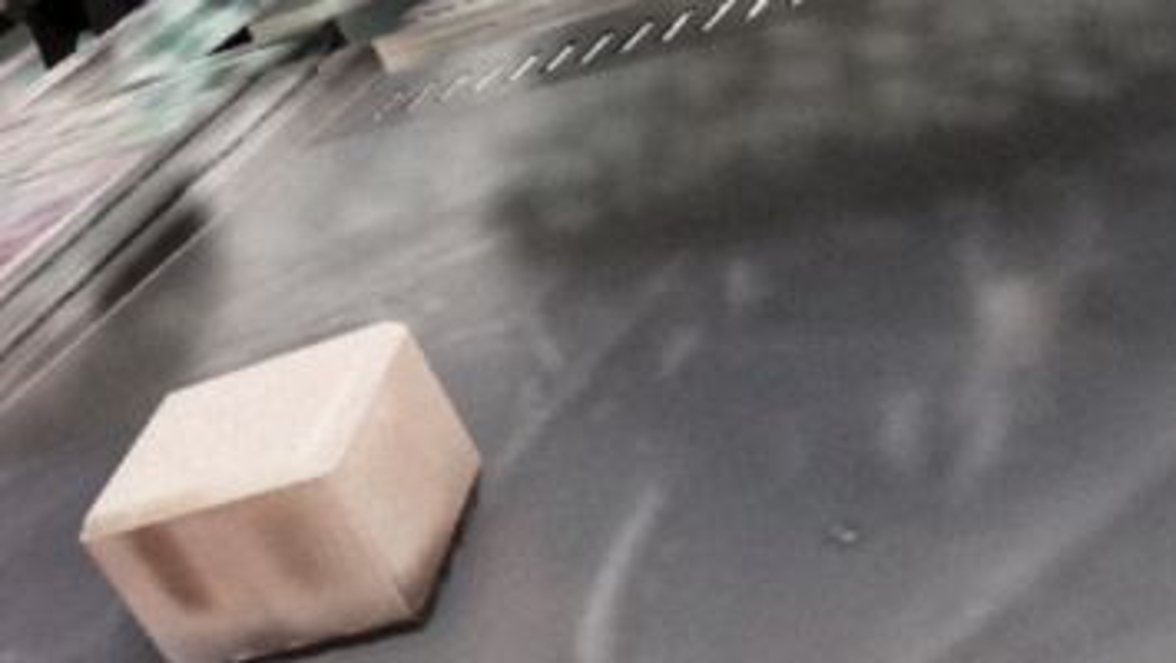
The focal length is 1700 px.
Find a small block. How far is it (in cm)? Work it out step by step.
Location: (299, 508)
Endpoints: (102, 570), (473, 446)
Span in pixels = sqrt((473 - 102)**2 + (570 - 446)**2) = 391 px
Actual span ~ 5.0 cm
Distance from the camera = focal length * actual span / span in pixels = 1700 * 5.0 / 391 = 21.7 cm
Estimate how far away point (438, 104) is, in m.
0.405
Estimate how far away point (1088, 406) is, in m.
0.183
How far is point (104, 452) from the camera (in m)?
0.306
